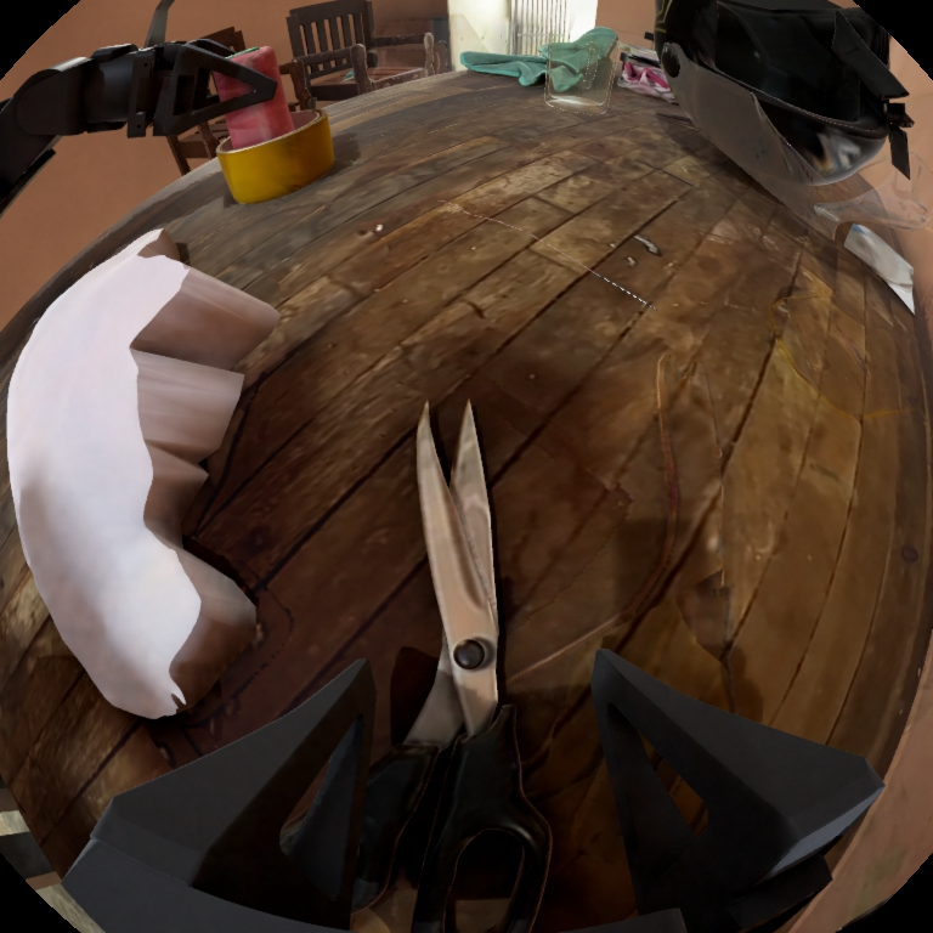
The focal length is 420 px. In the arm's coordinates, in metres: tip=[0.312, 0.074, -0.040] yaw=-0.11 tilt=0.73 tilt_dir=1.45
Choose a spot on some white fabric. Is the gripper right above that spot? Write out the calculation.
White fabric: at (158, 348)
Going straight down, the gripper lands at: (483, 674)
Gap right in the picture ≈ -0.129 m
Gap up in the picture ≈ 0.113 m
Picture right, in the arm's axes = (cos(yaw), sin(yaw)) = (cos(-0.11), sin(-0.11)) = (0.994, -0.110)
Picture up, in the arm's axes = (-sin(yaw), cos(yaw)) = (0.110, 0.994)
Move = gap right · picture right + gap up · picture up = -0.129 · (0.994, -0.110) + 0.113 · (0.110, 0.994) = (-0.116, 0.127) m
New position = tip + move = (0.312, 0.074) + (-0.116, 0.127) = (0.196, 0.201) m
Distance to move = √((-0.116)² + 0.127²) = 0.172 m
Lined up (within 0.02 m)? 0.172 ≥ 0.02, so no
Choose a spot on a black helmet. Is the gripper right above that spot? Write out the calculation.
Black helmet: at (767, 103)
Going straight down, the gripper lands at: (483, 674)
Gap right in the picture ≈ 0.238 m
Gap up in the picture ≈ 0.324 m
Picture right, in the arm's axes = (cos(yaw), sin(yaw)) = (cos(-0.11), sin(-0.11)) = (0.994, -0.110)
Picture up, in the arm's axes = (-sin(yaw), cos(yaw)) = (0.110, 0.994)
Move = gap right · picture right + gap up · picture up = 0.238 · (0.994, -0.110) + 0.324 · (0.110, 0.994) = (0.272, 0.296) m
New position = tip + move = (0.312, 0.074) + (0.272, 0.296) = (0.584, 0.370) m
Distance to move = √(0.272² + 0.296²) = 0.402 m
Lined up (within 0.02 m)? 0.402 ≥ 0.02, so no
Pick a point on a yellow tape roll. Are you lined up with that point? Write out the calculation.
Yellow tape roll: at (271, 160)
Going straight down, the gripper lands at: (483, 674)
Gap right in the picture ≈ -0.134 m
Gap up in the picture ≈ 0.301 m
Picture right, in the arm's axes = (cos(yaw), sin(yaw)) = (cos(-0.11), sin(-0.11)) = (0.994, -0.110)
Picture up, in the arm's axes = (-sin(yaw), cos(yaw)) = (0.110, 0.994)
Move = gap right · picture right + gap up · picture up = -0.134 · (0.994, -0.110) + 0.301 · (0.110, 0.994) = (-0.100, 0.314) m
New position = tip + move = (0.312, 0.074) + (-0.100, 0.314) = (0.212, 0.388) m
Distance to move = √((-0.100)² + 0.314²) = 0.330 m
Lined up (within 0.02 m)? 0.330 ≥ 0.02, so no
